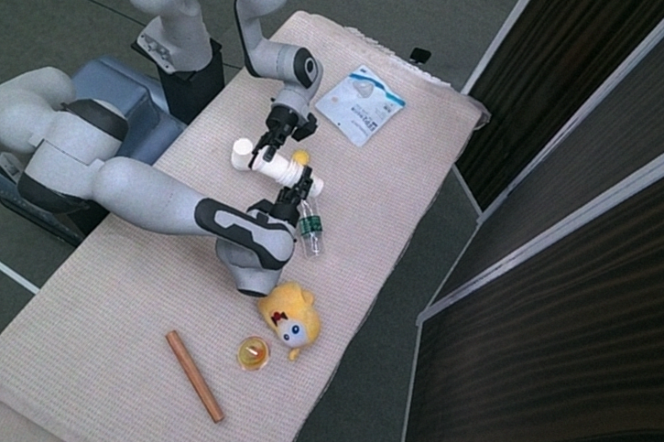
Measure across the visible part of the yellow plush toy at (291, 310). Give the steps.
Physical size ≈ 16.2 cm
Endpoints: (277, 287), (311, 344)
Size in pixels = sqrt((311 - 277)^2 + (344 - 287)^2) = 66 px
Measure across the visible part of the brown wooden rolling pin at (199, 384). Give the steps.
Physical size ≈ 24.1 cm
Endpoints: (169, 332), (220, 420)
Size in pixels = sqrt((220 - 169)^2 + (420 - 332)^2) = 102 px
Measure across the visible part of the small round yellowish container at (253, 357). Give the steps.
Physical size ≈ 8.6 cm
Endpoints: (253, 336), (253, 371)
Size in pixels = 371 - 336 = 35 px
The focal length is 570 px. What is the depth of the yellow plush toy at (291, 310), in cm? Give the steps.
Depth = focal length * physical size / size in pixels = 570 * 16.2 / 66 = 139.9 cm
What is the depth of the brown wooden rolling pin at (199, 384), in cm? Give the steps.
Depth = focal length * physical size / size in pixels = 570 * 24.1 / 102 = 134.7 cm
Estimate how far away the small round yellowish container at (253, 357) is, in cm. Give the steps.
Depth = focal length * physical size / size in pixels = 570 * 8.6 / 35 = 140.1 cm
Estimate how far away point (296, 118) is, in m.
1.46
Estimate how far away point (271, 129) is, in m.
1.43
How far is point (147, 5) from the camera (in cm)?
138.6
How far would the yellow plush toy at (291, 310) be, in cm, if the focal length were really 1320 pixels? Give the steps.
Depth = focal length * physical size / size in pixels = 1320 * 16.2 / 66 = 324.0 cm
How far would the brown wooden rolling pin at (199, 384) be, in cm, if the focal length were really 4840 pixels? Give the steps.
Depth = focal length * physical size / size in pixels = 4840 * 24.1 / 102 = 1143.6 cm
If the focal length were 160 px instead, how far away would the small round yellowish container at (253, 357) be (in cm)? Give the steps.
Depth = focal length * physical size / size in pixels = 160 * 8.6 / 35 = 39.3 cm
